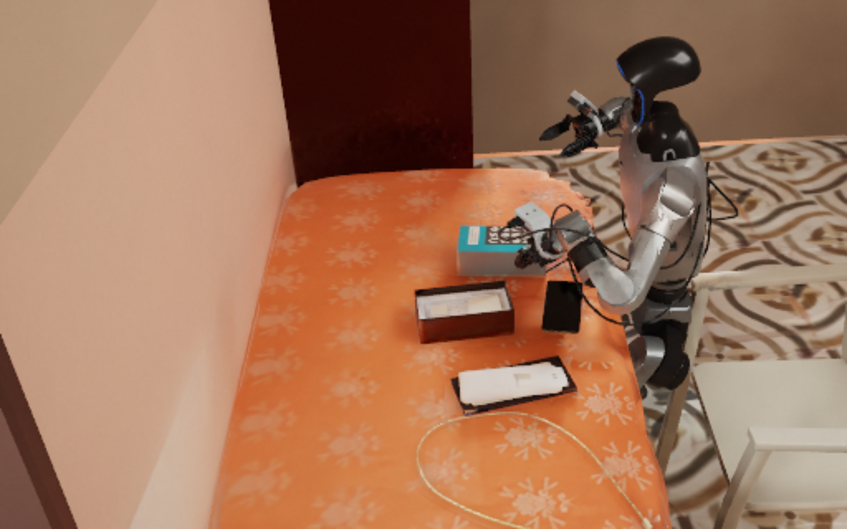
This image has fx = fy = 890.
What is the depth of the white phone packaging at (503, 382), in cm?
158.5
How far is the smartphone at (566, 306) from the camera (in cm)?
173.1
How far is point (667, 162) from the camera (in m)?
1.577
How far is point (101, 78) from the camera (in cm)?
103.5
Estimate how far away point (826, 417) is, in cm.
192.4
